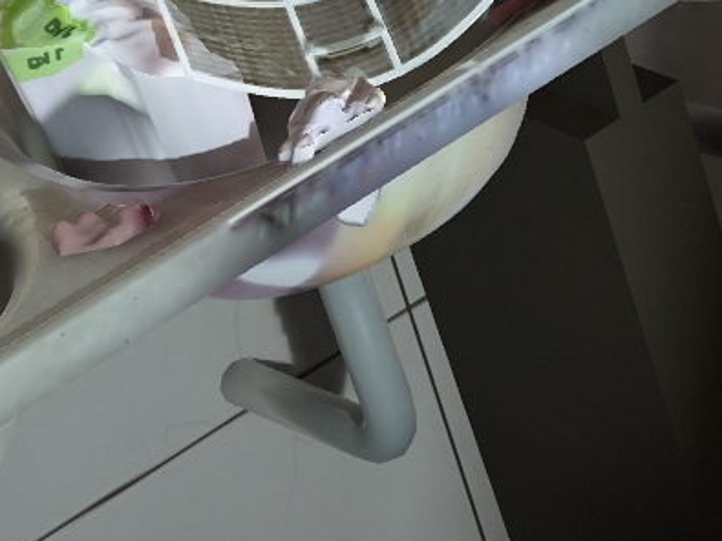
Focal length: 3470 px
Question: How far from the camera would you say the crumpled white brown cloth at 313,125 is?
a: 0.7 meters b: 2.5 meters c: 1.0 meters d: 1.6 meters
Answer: b: 2.5 meters

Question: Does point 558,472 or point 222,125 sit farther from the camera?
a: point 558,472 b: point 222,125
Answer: a: point 558,472

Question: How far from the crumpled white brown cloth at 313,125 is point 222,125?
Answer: 0.1 meters

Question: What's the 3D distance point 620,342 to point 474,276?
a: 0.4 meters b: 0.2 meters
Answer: b: 0.2 meters

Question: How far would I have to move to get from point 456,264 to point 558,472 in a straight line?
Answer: 0.2 meters

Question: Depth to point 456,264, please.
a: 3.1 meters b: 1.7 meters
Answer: a: 3.1 meters

